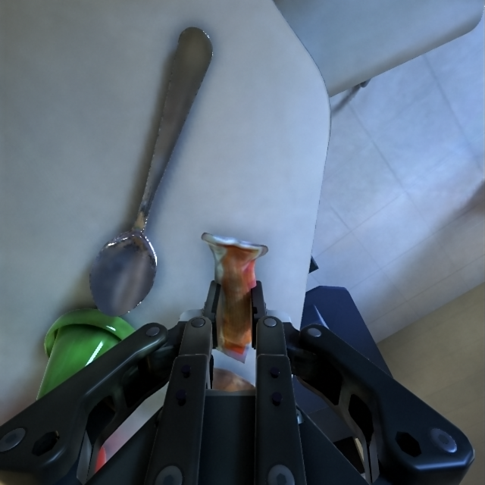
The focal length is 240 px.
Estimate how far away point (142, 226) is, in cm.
14.8
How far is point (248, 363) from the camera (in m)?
0.209
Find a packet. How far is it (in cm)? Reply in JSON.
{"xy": [238, 335], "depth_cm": 15.2}
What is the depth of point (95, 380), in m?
0.082
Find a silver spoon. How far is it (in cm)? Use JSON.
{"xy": [126, 267], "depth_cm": 16.1}
